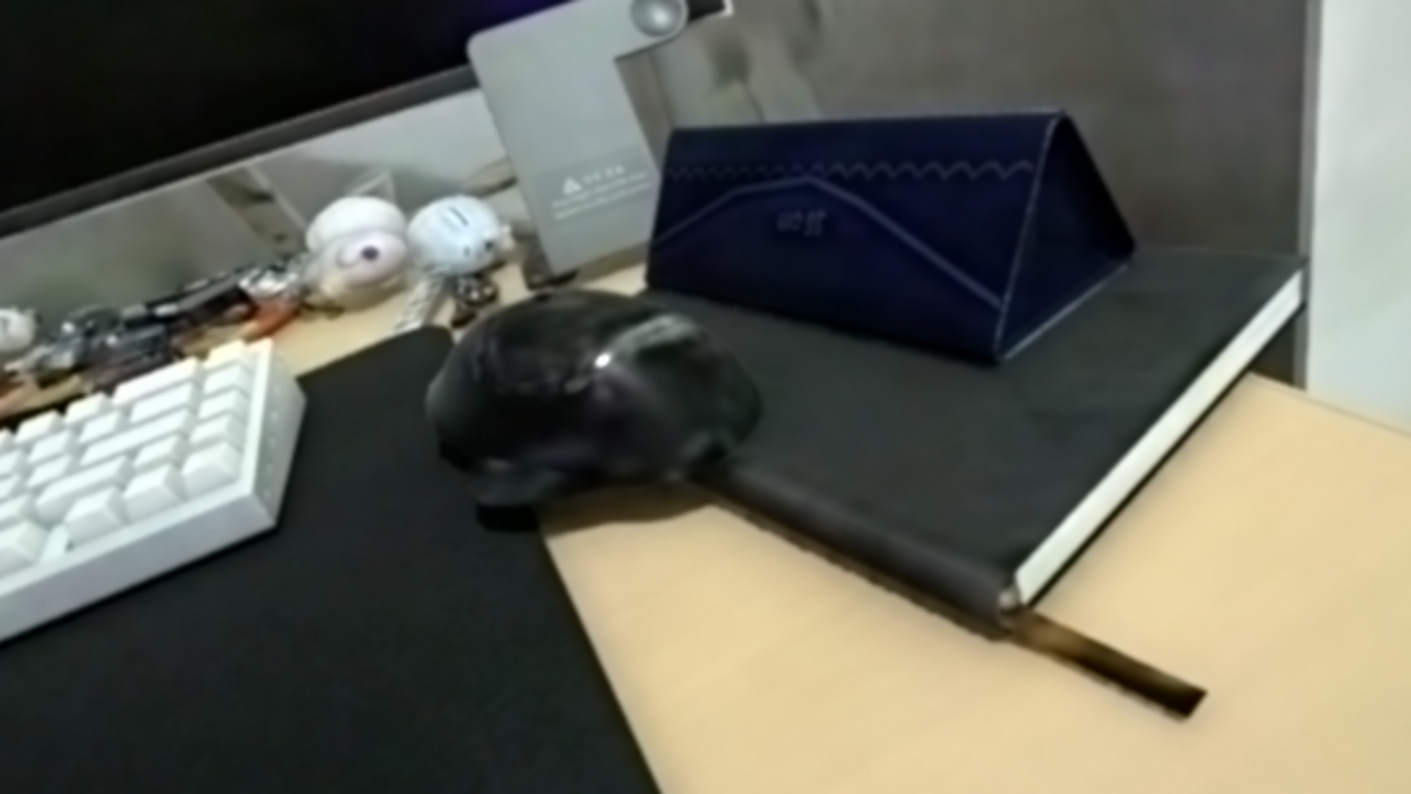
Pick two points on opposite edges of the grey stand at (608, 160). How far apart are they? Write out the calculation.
Real size: about 13.1 cm
Edges: (571, 3), (629, 249)
Apparent size = sqrt((629 - 571)^2 + (249 - 3)^2) = 253 px
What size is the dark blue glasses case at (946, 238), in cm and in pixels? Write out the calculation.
Real size: about 17.4 cm
Edges: (648, 250), (1132, 232)
Apparent size = sqrt((1132 - 648)^2 + (250 - 232)^2) = 484 px
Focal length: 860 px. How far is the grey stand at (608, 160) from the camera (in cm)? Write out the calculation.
Distance from the camera = focal length * real size / apparent size = 860 * 13.1 / 253 = 44.5 cm
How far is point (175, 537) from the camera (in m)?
0.279
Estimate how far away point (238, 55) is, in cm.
48.4
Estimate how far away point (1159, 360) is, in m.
0.208
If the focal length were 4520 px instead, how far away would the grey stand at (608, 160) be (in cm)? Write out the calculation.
Distance from the camera = focal length * real size / apparent size = 4520 * 13.1 / 253 = 234.0 cm
